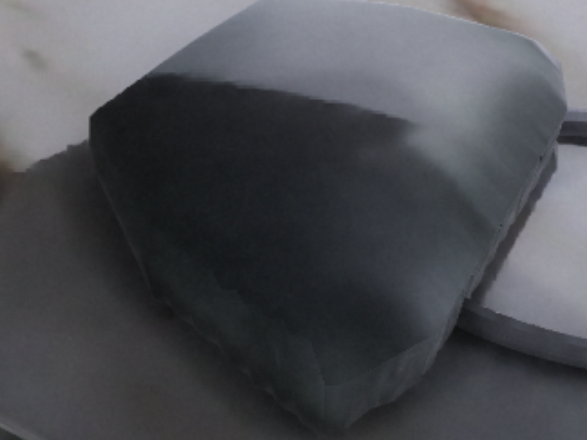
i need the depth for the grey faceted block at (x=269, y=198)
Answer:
Approximately 65 cm.
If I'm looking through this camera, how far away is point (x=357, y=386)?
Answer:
Approximately 61 cm.
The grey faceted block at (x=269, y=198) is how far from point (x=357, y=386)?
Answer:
Approximately 5 cm.
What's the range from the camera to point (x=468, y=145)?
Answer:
Approximately 68 cm.
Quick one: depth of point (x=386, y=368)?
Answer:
Approximately 62 cm.
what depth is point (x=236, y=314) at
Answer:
Approximately 63 cm.
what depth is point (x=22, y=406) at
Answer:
Approximately 61 cm.
